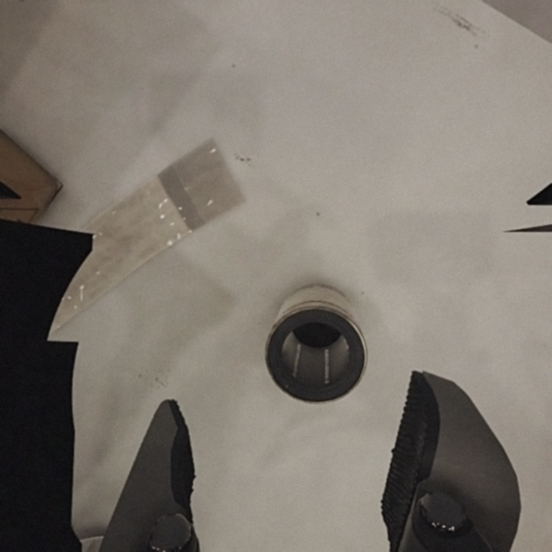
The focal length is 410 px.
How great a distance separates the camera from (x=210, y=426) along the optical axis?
0.969 ft

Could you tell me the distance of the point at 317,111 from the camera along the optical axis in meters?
0.26

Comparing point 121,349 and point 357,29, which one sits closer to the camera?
point 357,29

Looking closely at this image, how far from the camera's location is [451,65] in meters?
0.24

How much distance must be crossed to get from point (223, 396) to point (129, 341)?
0.08 meters

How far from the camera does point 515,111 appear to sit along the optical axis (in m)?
0.24

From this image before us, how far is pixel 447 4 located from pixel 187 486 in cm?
28.1

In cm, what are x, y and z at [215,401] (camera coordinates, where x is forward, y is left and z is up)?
(29.2, 4.4, -9.0)

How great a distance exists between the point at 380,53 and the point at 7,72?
0.25 m

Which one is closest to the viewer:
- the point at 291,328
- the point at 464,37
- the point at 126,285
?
the point at 291,328

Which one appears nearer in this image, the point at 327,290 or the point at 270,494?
the point at 327,290

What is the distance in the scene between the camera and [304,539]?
0.985 feet

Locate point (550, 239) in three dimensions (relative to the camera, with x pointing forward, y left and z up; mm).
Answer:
(251, -169, 23)

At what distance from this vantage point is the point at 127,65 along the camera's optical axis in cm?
26.5

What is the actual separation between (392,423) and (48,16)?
35.4 centimetres

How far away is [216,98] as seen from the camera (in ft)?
0.86

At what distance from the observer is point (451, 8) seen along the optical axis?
0.24 metres

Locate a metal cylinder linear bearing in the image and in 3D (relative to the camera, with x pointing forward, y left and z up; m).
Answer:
(316, 302), at (0.211, -0.021, -0.014)
